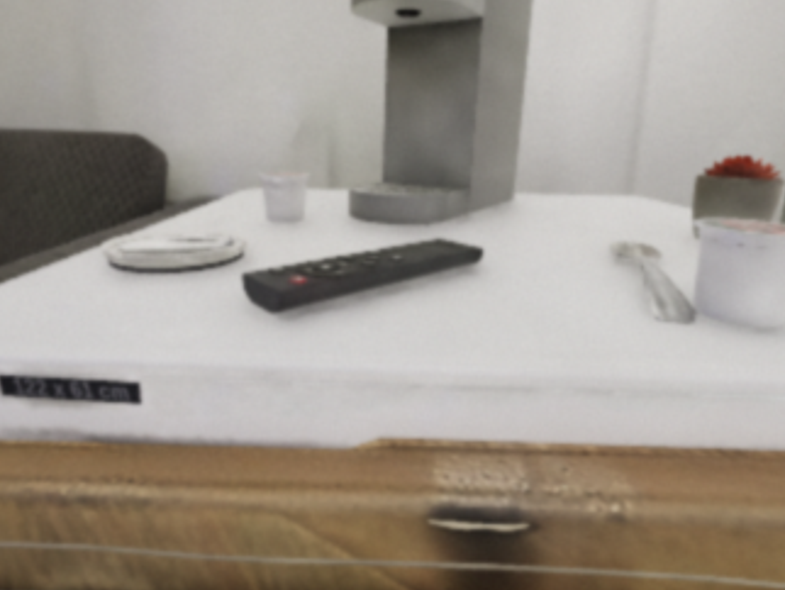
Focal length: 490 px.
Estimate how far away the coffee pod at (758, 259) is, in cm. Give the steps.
Actual span: about 4.8 cm
Edges: (758, 221), (758, 326)
Span in the image = 326 - 221 = 105 px
Depth = focal length * actual span / span in the image = 490 * 4.8 / 105 = 22.4 cm
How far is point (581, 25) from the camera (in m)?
0.871
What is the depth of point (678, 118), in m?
0.905
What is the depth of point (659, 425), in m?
0.188
